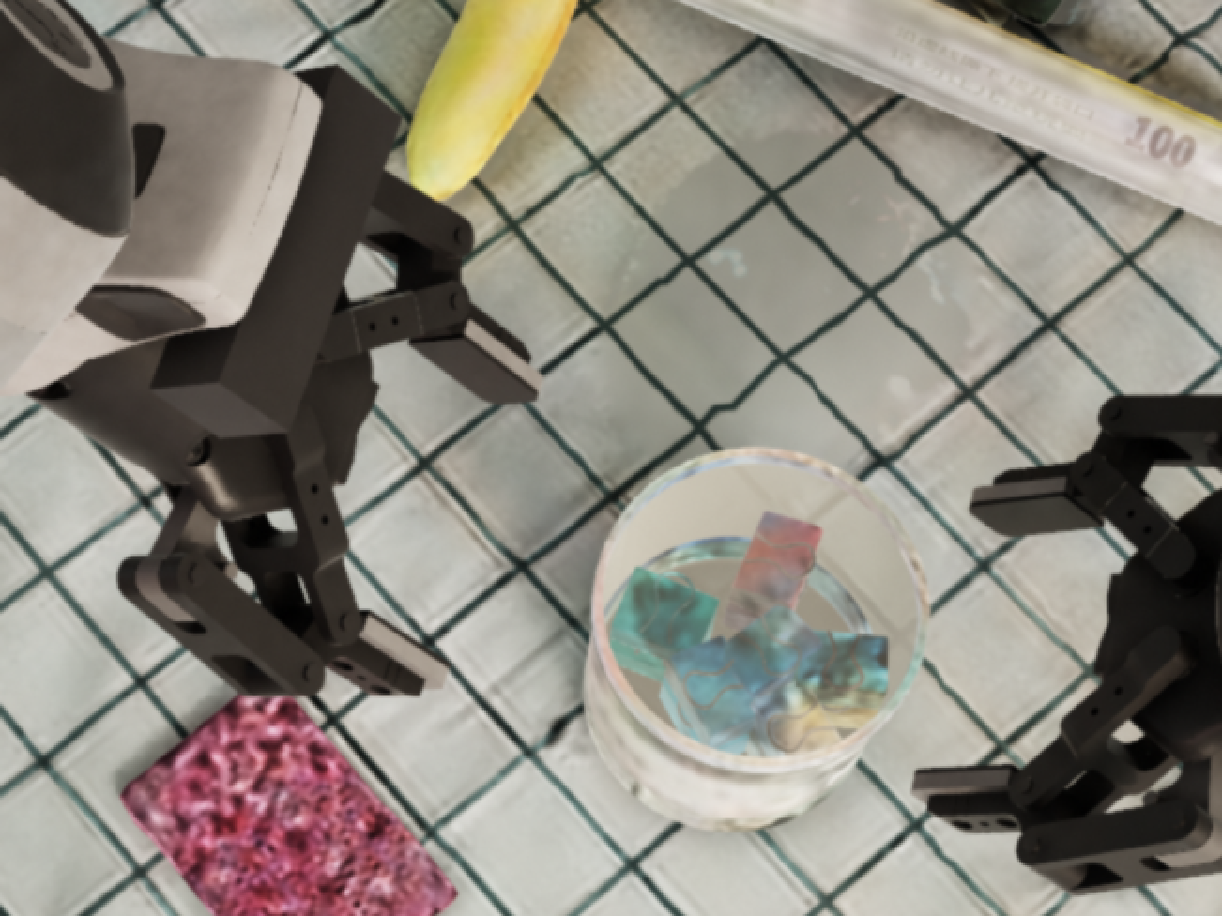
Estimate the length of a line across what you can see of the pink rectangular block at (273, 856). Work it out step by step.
True size: about 6.1 cm
Opposite edges: (210, 910), (363, 781)
Size in the image = sqrt((363 - 210)^2 + (910 - 781)^2) = 200 px
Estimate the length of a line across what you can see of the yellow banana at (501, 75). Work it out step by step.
True size: about 3.4 cm
Opposite edges: (443, 52), (536, 90)
Size in the image = sqrt((536 - 443)^2 + (90 - 52)^2) = 100 px
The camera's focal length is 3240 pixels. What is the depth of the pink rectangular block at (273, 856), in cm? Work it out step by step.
Depth = focal length * true size / size in the image = 3240 * 6.1 / 200 = 98.8 cm
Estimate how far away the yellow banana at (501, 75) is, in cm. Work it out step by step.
Depth = focal length * true size / size in the image = 3240 * 3.4 / 100 = 110.2 cm
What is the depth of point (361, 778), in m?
1.005
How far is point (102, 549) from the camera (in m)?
1.034
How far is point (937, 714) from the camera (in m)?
1.035
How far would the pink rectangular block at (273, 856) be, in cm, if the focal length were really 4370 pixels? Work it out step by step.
Depth = focal length * true size / size in the image = 4370 * 6.1 / 200 = 133.3 cm
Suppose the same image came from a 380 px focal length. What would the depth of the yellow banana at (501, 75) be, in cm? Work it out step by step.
Depth = focal length * true size / size in the image = 380 * 3.4 / 100 = 12.9 cm
